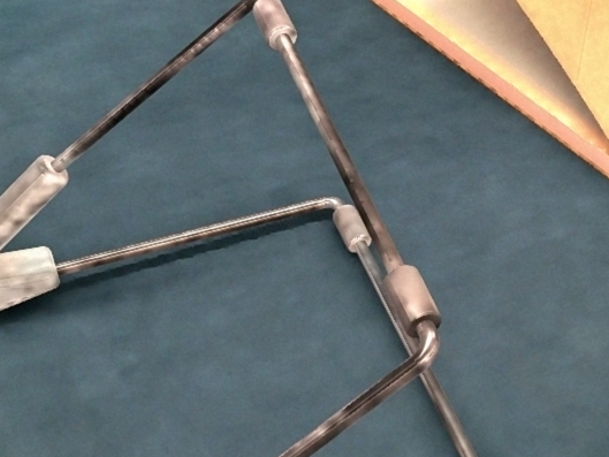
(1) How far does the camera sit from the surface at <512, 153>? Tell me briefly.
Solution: The surface at <512, 153> is at a depth of 48.9 centimeters.
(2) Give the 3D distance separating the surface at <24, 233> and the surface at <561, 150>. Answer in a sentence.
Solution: The real-world distance between the surface at <24, 233> and the surface at <561, 150> is approximately 20.0 centimeters.
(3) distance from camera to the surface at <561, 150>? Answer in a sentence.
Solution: Relative to the camera, the surface at <561, 150> sits at a depth of 49.0 centimeters.
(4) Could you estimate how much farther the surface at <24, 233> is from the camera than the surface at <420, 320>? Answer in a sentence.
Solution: Taking the surface at <420, 320> as the reference, the surface at <24, 233> is farther away by 17.2 centimeters.
